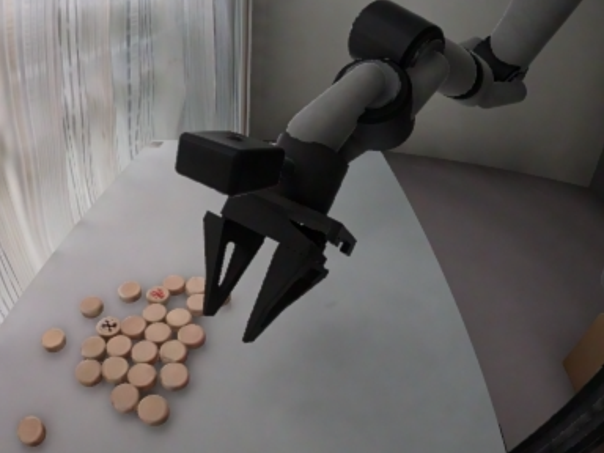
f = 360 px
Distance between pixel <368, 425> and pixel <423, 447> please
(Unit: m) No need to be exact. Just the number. 0.05
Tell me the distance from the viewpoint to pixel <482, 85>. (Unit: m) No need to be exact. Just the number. 0.37
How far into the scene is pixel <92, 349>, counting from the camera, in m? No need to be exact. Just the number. 0.28
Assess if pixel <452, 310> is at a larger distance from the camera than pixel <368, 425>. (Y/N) Y
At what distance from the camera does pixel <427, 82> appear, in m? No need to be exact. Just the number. 0.24
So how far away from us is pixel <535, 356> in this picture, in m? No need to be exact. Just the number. 1.23
